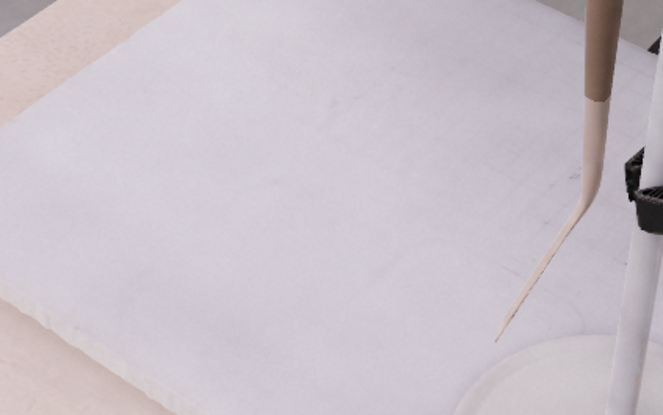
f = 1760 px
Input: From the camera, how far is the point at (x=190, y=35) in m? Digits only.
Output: 1.45
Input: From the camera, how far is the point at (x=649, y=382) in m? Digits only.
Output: 1.15
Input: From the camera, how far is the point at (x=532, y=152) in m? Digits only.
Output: 1.33
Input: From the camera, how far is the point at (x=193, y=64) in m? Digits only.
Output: 1.42
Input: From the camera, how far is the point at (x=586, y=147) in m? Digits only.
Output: 0.94
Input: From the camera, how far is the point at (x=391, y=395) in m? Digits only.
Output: 1.16
